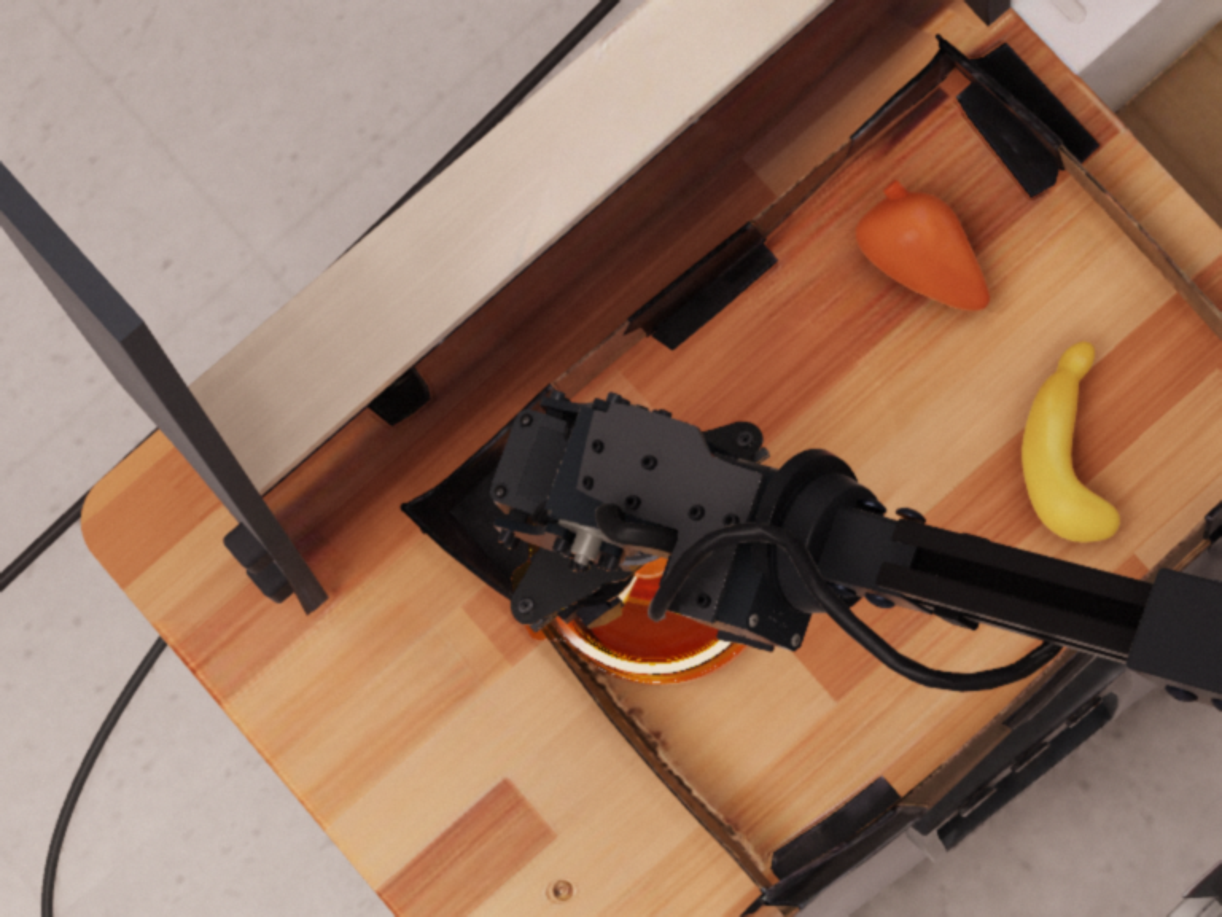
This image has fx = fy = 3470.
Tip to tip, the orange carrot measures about 0.05 m.
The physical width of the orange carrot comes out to 0.03 m.
